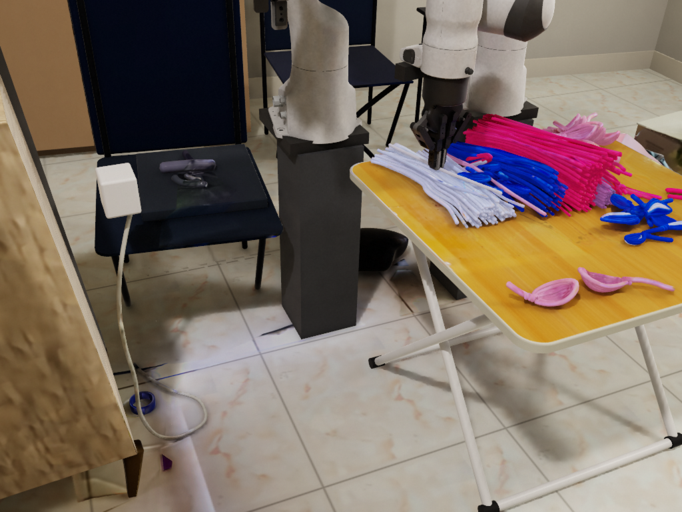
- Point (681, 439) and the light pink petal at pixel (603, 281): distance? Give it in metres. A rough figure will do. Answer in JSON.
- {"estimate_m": 0.6}
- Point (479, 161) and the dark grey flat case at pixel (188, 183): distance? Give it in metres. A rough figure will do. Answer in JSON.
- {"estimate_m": 0.6}
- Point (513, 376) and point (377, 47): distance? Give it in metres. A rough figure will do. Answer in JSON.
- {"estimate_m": 1.9}
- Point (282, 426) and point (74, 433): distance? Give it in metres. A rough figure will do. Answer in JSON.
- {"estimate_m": 0.4}
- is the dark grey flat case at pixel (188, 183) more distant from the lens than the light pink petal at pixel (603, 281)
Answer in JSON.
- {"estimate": true}
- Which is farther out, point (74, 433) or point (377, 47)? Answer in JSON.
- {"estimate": "point (377, 47)"}
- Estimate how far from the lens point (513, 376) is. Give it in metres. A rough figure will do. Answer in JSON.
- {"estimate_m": 1.5}
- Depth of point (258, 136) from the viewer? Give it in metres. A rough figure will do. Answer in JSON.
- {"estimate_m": 2.6}
